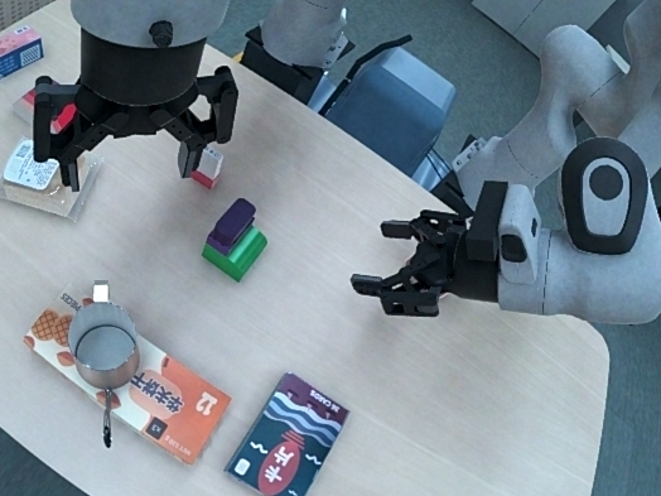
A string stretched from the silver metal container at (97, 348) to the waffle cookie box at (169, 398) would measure 3.6 in.
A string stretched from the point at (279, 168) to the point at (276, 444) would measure 16.3 in.
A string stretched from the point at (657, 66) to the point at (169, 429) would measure 31.4 in.
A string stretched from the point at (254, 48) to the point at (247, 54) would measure 1.0 in.
